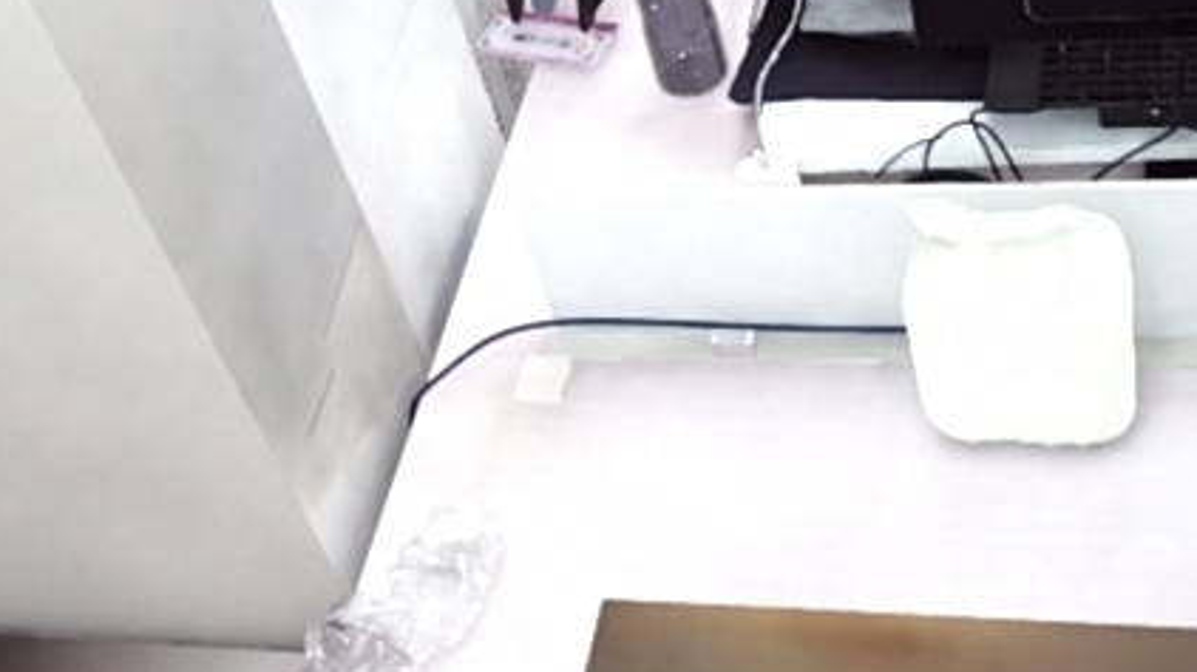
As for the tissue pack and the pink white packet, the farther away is the pink white packet.
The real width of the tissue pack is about fifteen centimetres.
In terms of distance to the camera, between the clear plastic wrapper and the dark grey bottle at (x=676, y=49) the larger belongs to the dark grey bottle.
